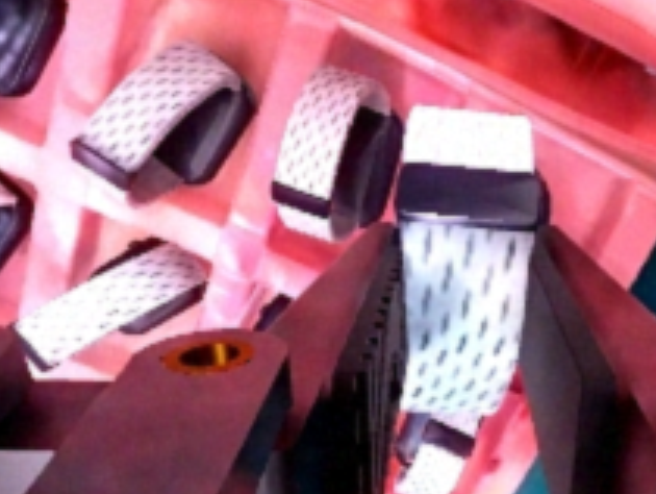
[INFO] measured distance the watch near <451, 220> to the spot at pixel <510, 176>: 0.011 meters
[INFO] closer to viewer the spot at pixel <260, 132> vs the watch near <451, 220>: the watch near <451, 220>
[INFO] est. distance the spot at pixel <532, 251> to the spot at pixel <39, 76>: 0.270 meters
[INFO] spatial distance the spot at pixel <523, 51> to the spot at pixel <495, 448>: 0.176 meters
